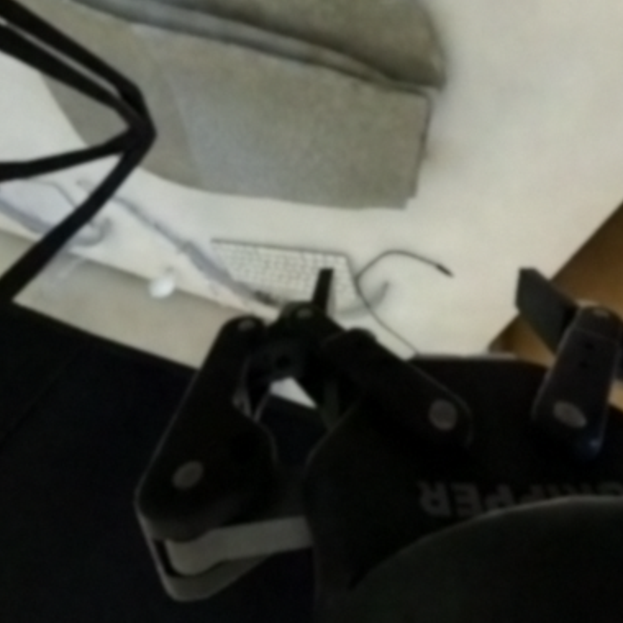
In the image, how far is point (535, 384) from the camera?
0.082 m

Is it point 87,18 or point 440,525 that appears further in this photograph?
point 87,18

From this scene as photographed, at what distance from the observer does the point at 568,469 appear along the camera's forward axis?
0.066 m

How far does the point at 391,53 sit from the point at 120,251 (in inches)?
31.68

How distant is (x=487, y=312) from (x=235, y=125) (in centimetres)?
45.1

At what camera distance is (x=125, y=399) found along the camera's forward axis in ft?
2.028

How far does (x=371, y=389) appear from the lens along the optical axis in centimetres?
8.3

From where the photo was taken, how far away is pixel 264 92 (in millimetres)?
245

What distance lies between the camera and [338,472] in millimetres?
73

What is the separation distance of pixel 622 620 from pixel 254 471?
0.056 metres

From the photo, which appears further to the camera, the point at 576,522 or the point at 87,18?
the point at 87,18

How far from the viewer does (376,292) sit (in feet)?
1.865

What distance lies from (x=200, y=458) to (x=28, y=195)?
926mm

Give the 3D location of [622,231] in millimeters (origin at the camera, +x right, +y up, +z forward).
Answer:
(418, 108, 354)

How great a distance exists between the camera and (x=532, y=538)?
0.037m

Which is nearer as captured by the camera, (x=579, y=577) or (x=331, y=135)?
(x=579, y=577)

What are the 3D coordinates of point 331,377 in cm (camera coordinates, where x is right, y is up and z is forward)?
(0.8, -1.5, 10.0)
